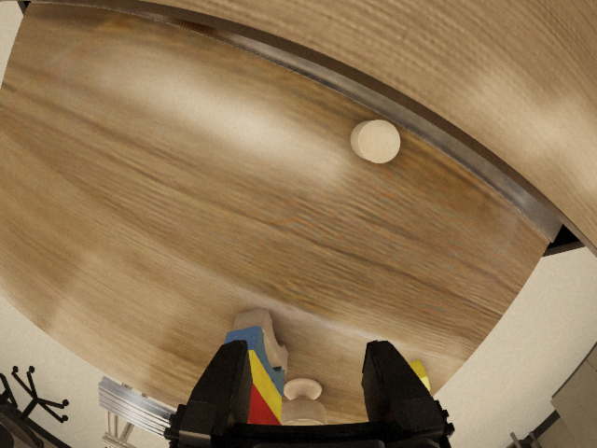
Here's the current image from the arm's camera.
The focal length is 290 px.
The estimated distance from the light wooden cylinder at (381, 149) to the blue block at (253, 343) is 164 mm.
The picture puts pixel (493, 109) at a depth of 77 mm.
Seen from the camera, the blue block at (253, 343) lies at a depth of 201 mm.
A straight line from pixel (47, 235) to the wooden egg cup at (306, 404) would be 325 mm long.
The estimated depth of the wooden egg cup at (306, 404) from the camera is 242 mm.
